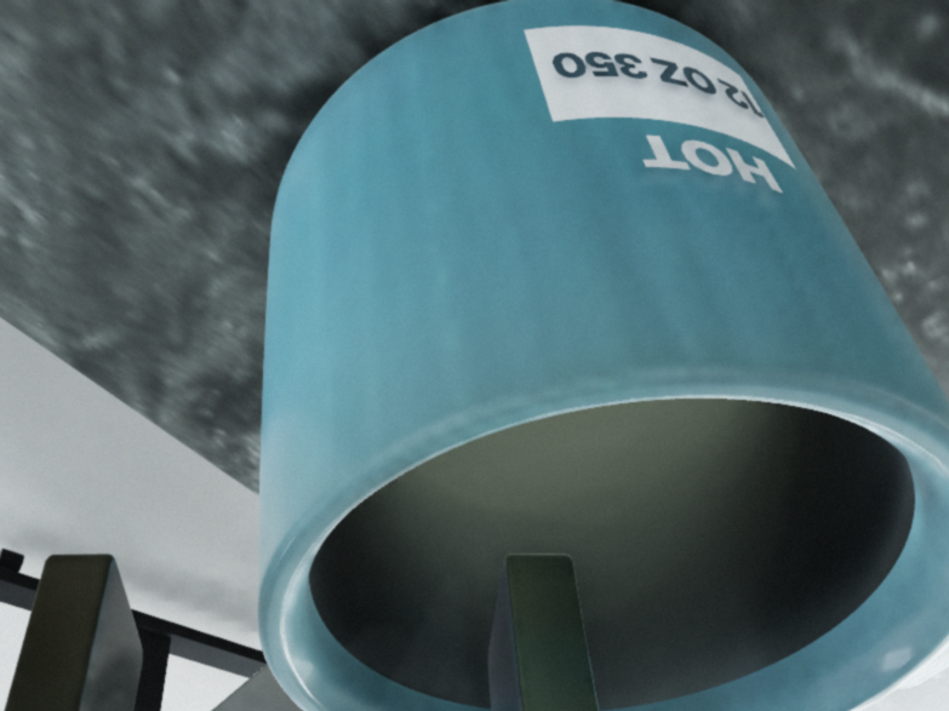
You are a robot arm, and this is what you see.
my fingertips and the surface at (776, 189): how far apart?
a. 47mm
b. 149mm
c. 101mm
d. 69mm
Answer: d
fingertips to the surface at (596, 50) under 40mm?
a. Yes
b. No
Answer: b
what's the side-to-side gap from the fingers to the surface at (438, 18)
Answer: 18mm to the right.
